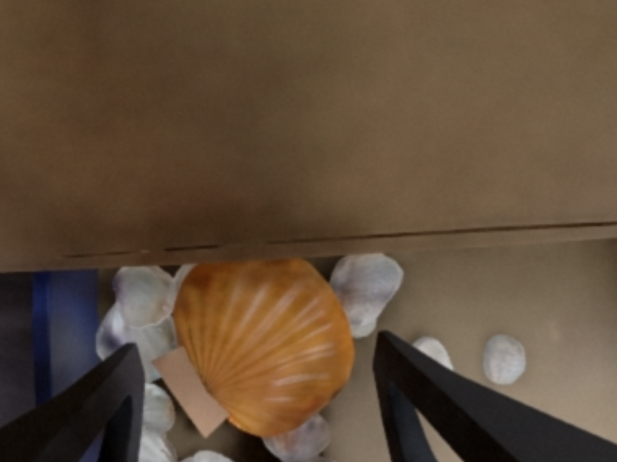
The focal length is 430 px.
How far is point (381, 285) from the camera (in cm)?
13.7
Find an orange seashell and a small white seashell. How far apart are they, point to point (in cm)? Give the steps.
Orange seashell: pixel (262, 379), depth ≈ 12.9 cm
Small white seashell: pixel (508, 360), depth ≈ 14.2 cm
Difference across the image ≈ 9.4 cm
Depth difference = 14.2 - 12.9 = 1.3 cm
Straight-line distance = sqrt(difference across the image^2 + depth difference^2) = sqrt(9.4^2 + 1.3^2) = 9.5 cm
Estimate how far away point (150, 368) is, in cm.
14.0
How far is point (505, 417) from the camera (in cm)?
6.1
